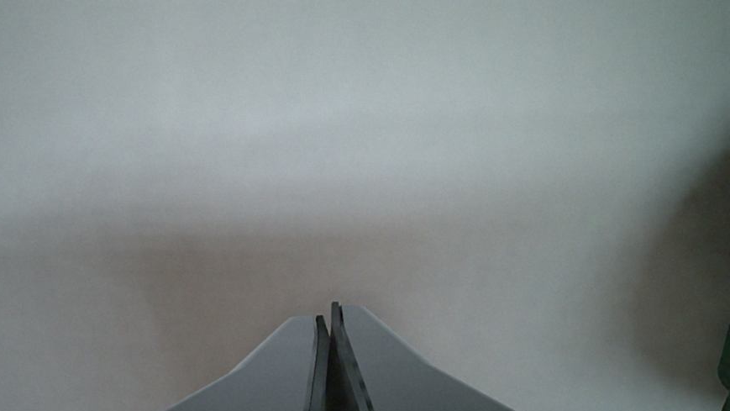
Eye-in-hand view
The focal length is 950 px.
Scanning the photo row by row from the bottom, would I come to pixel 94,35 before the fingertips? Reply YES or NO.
NO.
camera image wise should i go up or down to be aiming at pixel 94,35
Up.
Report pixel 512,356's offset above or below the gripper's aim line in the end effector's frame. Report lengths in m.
Down by 0.015 m.
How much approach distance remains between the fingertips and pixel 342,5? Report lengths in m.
0.009 m.
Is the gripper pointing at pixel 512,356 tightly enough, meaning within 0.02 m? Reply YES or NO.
NO.
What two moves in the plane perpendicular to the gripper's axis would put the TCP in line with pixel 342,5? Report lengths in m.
Right by 0.002 m and up by 0.041 m.
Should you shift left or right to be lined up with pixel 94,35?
Left.
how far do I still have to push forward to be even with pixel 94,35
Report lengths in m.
0.012 m.
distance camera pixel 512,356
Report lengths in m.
0.144 m.
